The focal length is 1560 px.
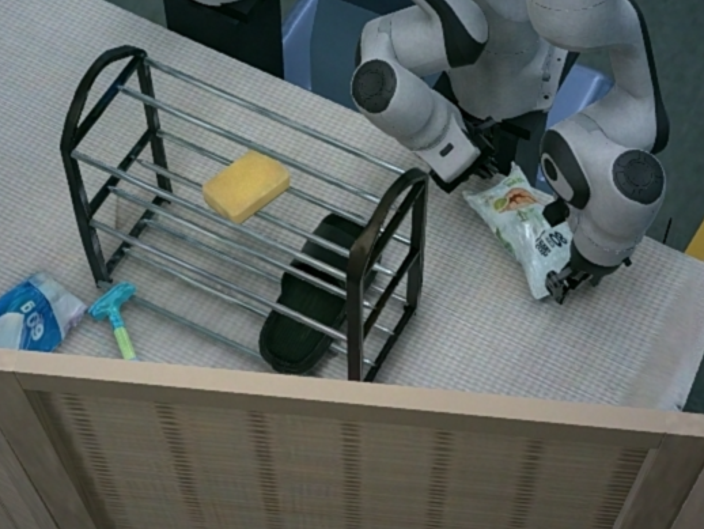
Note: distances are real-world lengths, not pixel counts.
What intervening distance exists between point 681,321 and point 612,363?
126mm

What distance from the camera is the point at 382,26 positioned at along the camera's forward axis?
6.950 feet

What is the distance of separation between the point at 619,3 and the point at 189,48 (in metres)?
0.87

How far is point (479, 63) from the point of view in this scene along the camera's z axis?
2325 millimetres

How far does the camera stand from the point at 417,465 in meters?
1.19

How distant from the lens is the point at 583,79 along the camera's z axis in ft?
9.94

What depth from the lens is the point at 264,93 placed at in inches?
96.38

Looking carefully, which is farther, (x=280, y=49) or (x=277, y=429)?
(x=280, y=49)

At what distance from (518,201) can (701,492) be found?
1210 mm

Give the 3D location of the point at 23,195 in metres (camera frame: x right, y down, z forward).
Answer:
(-0.491, -0.104, 2.343)

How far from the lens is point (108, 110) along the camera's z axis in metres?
2.43

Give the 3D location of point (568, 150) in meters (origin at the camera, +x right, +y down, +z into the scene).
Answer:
(0.275, -0.145, 1.979)

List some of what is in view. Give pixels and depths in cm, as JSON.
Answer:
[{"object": "shoe rack", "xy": [359, 260], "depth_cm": 184.6}]

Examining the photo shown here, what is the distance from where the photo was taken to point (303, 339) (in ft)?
7.10

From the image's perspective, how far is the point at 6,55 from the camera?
97.91 inches

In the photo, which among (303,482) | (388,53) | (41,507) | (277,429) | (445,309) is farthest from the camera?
(445,309)

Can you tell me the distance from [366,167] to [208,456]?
47.25 inches

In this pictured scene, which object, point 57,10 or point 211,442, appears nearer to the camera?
point 211,442
